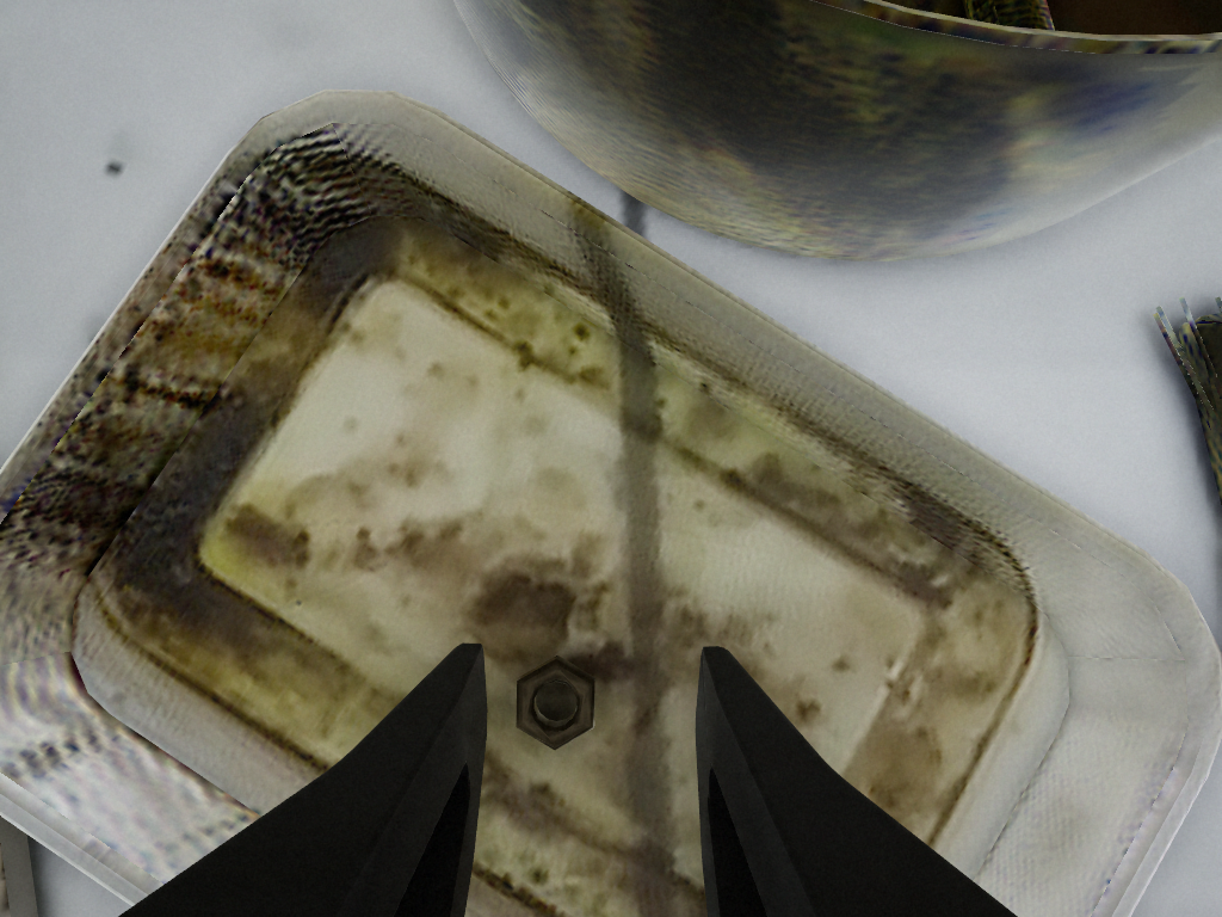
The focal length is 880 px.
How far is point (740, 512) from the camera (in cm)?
15.4
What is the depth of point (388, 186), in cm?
15.2
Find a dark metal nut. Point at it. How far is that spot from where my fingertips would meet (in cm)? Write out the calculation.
Where the fingertips would meet: at (592, 682), depth ≈ 11.4 cm
Dark metal nut: at (554, 670), depth ≈ 14.4 cm
Ahead = object depth − fingertip depth = 14.4 − 11.4 = 3.0 cm
Right of the fingertips ≈ -0.7 cm
Down from the fingertips ≈ 0.6 cm
Total distance = √(ahead² + right² + down²) = √(3.0² + (-0.7)² + 0.6²) = 3.1 cm
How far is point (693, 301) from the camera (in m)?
0.138
